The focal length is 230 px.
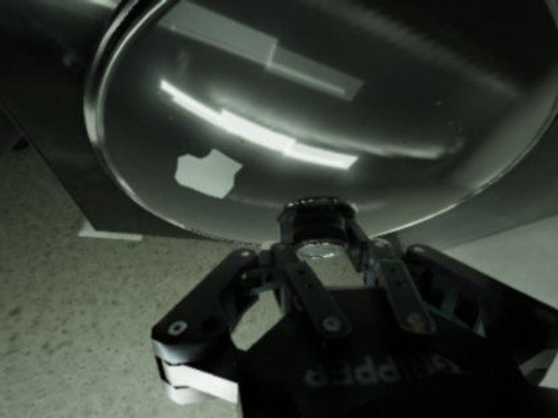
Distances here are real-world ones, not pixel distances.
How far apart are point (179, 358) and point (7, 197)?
14.96 inches

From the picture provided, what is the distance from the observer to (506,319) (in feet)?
0.246

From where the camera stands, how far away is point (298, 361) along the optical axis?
66mm

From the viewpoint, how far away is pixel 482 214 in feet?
0.815

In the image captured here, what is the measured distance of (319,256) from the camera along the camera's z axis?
0.542 feet

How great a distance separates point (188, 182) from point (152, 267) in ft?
0.778

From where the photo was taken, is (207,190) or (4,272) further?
(4,272)

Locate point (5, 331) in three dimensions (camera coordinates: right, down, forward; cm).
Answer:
(-27.7, 12.4, 24.6)

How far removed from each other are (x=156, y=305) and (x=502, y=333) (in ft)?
1.082

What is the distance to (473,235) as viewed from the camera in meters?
0.310

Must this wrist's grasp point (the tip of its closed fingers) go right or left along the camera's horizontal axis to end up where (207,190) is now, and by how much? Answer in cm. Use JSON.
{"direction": "left", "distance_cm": 6.8}

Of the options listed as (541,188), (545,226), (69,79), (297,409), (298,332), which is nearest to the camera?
(297,409)

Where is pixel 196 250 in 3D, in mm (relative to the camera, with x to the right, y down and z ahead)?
(-120, 60, 346)

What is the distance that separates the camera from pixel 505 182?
190mm

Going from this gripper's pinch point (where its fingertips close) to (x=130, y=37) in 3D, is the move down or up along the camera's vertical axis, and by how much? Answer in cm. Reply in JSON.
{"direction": "up", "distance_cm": 7.3}

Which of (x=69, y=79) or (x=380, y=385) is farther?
(x=69, y=79)

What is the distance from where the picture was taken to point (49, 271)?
0.914 ft

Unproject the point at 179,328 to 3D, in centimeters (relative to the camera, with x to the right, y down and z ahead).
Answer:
(-3.1, 3.8, 7.5)

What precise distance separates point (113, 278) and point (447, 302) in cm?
34.4

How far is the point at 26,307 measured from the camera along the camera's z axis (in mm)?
259

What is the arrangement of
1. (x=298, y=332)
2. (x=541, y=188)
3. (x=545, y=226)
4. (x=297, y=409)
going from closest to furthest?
1. (x=297, y=409)
2. (x=298, y=332)
3. (x=541, y=188)
4. (x=545, y=226)

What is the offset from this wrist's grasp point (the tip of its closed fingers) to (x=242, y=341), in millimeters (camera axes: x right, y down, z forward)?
(-75, 161, 144)

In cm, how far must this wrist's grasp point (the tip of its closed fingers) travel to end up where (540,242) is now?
33.6

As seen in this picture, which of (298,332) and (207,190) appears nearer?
(298,332)

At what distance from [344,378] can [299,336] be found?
0.056ft

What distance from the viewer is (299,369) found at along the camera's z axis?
0.207ft

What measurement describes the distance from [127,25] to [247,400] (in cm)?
11.8
